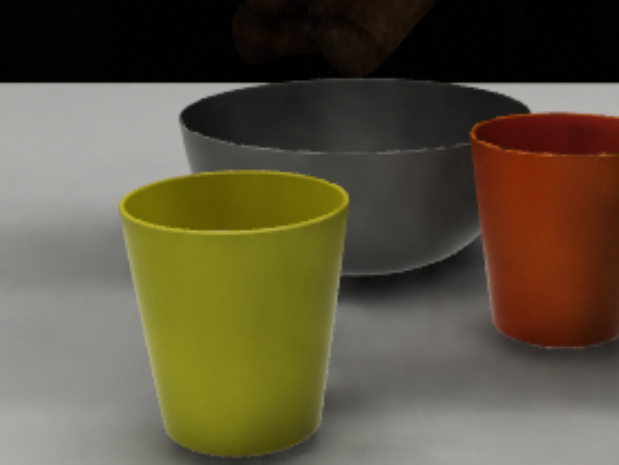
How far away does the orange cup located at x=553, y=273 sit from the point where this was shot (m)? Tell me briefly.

About 0.528 m.

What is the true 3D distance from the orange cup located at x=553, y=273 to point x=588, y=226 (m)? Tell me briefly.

The distance is about 0.024 m.

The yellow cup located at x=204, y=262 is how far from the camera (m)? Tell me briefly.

0.425 m or so.

